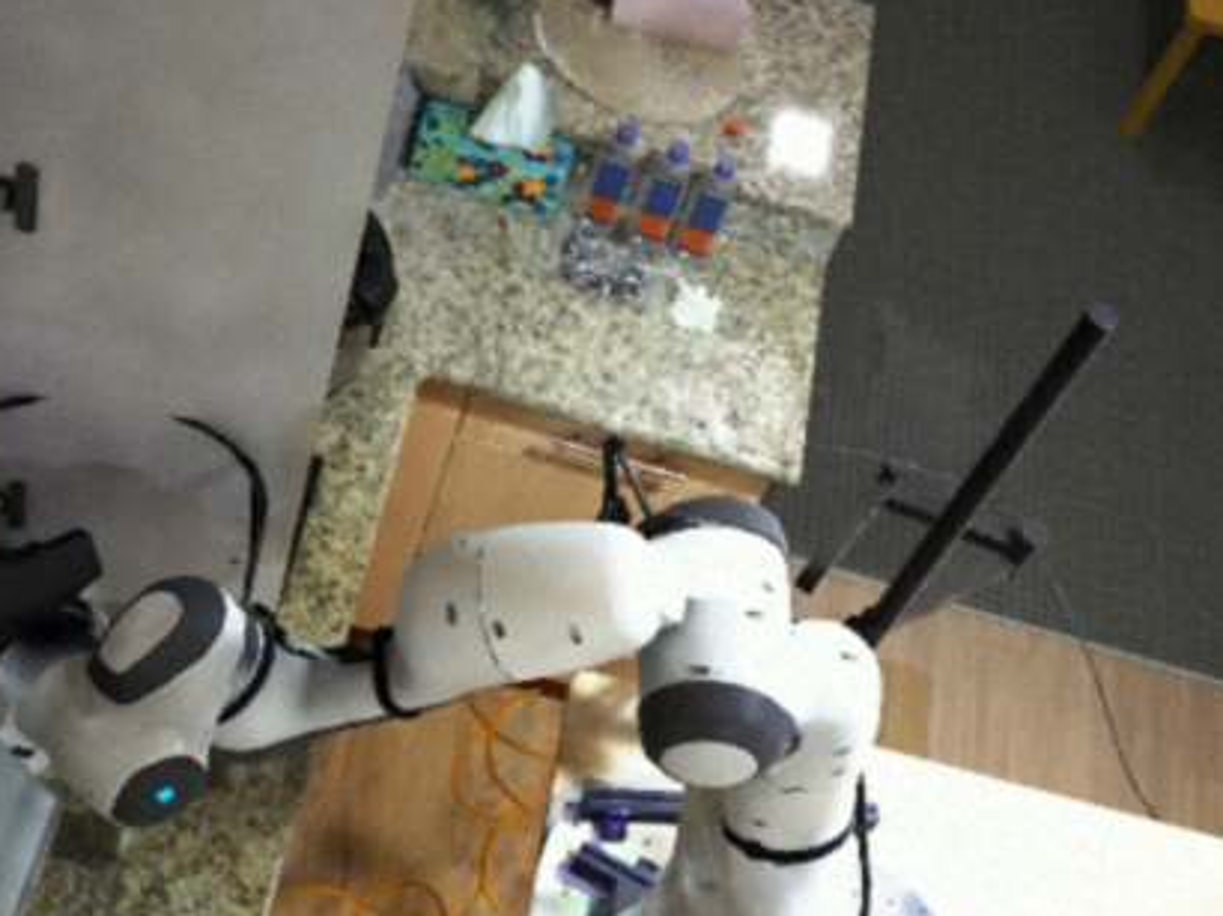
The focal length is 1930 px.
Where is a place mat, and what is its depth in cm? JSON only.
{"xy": [669, 96], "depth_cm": 299.7}
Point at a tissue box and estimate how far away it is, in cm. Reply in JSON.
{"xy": [481, 144], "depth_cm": 286.8}
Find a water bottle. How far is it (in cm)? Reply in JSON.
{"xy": [654, 213], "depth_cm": 290.5}
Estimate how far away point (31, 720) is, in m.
1.423
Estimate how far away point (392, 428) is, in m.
2.646
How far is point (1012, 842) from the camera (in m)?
2.202
